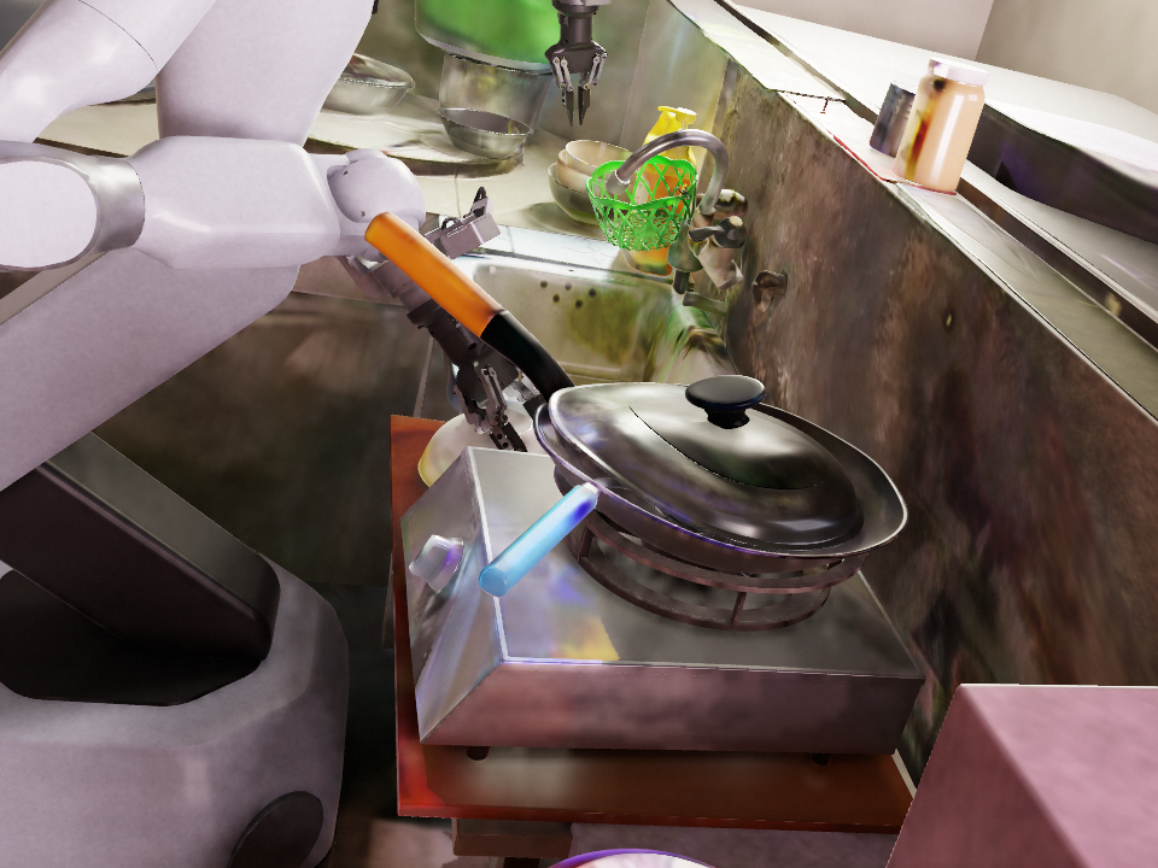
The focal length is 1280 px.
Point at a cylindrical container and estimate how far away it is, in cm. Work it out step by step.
Position in the image: (940, 141)
Opposite edges: (922, 186), (955, 81)
Span in the image = √((955 − 922)² + (186 − 81)²) = 110 px
True span ≈ 10.8 cm
Distance = focal length × true span ÷ span in the image = 1280 × 10.8 ÷ 110 = 125.7 cm
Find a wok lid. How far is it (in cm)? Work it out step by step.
Position in the image: (726, 455)
Opposite edges: (606, 383), (857, 533)
Span in the image = √((857 − 606)² + (533 − 383)²) = 292 px
True span ≈ 24.0 cm
Distance = focal length × true span ÷ span in the image = 1280 × 24.0 ÷ 292 = 105.2 cm
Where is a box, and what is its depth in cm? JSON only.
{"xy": [1157, 194], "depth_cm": 131.7}
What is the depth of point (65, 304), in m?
1.28
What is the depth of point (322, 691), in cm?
155.8
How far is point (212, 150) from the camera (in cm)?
106.0
